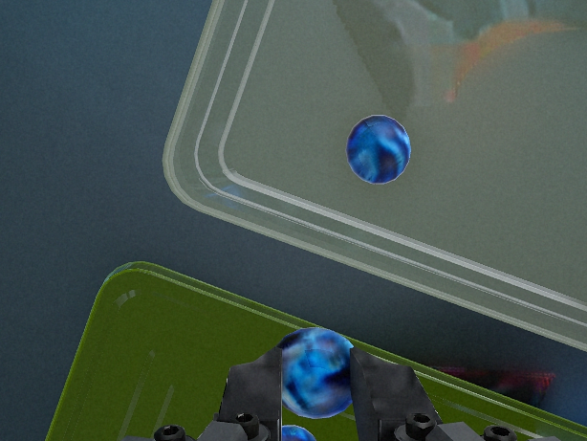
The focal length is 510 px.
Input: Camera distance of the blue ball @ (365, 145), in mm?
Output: The camera is separated from the blue ball @ (365, 145) by 208mm.
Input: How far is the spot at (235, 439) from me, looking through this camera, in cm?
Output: In camera coordinates, the spot at (235, 439) has a depth of 7.8cm.
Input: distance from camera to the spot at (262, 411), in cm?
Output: Measured from the camera, the spot at (262, 411) is 10.2cm away.
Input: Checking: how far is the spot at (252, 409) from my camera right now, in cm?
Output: Seen from the camera, the spot at (252, 409) lies at a depth of 10.3cm.
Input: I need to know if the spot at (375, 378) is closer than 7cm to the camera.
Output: no
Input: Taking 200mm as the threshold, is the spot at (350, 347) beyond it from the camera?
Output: no
